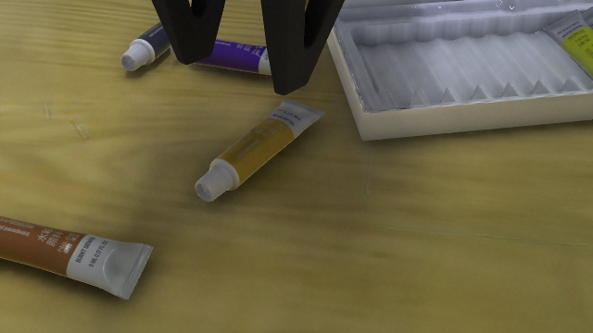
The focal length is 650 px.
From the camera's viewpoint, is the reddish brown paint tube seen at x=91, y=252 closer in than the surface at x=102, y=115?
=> Yep.
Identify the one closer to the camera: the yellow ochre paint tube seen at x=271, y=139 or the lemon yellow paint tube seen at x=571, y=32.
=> The yellow ochre paint tube.
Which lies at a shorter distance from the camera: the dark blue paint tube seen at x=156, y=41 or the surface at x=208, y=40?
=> The surface at x=208, y=40.
